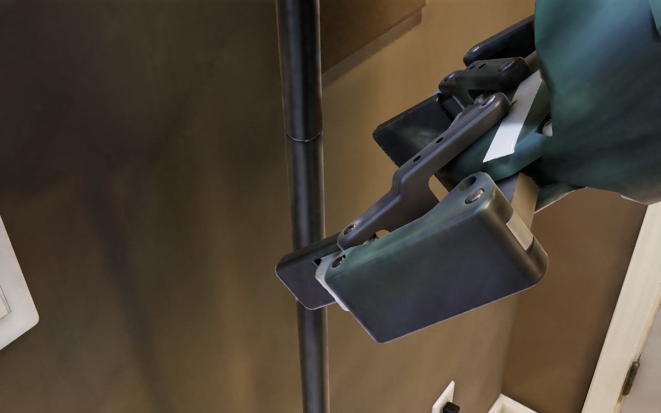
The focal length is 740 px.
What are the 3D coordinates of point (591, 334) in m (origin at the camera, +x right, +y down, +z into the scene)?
(0.501, 0.245, 1.426)

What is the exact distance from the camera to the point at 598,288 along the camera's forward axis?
1359 millimetres

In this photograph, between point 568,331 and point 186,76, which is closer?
point 186,76

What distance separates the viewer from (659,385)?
139.0cm

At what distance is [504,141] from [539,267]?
40 mm

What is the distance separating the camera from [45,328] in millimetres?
473

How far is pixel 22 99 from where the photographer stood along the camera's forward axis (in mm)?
398

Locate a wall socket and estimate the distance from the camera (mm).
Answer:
(444, 397), 1289 mm

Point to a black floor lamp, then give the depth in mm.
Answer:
(300, 72), 261 mm

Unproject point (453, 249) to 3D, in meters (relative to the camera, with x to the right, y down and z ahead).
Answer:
(0.031, 0.011, 0.189)

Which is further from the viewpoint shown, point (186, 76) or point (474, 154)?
point (186, 76)

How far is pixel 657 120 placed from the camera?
0.18 metres

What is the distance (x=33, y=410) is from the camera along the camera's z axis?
1.613ft

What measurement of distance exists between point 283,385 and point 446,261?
24.25 inches

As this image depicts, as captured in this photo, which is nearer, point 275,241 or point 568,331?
point 275,241

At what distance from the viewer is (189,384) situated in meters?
0.63

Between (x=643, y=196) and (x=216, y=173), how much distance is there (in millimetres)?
391

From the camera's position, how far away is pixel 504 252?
185mm

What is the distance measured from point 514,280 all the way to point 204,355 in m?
0.48
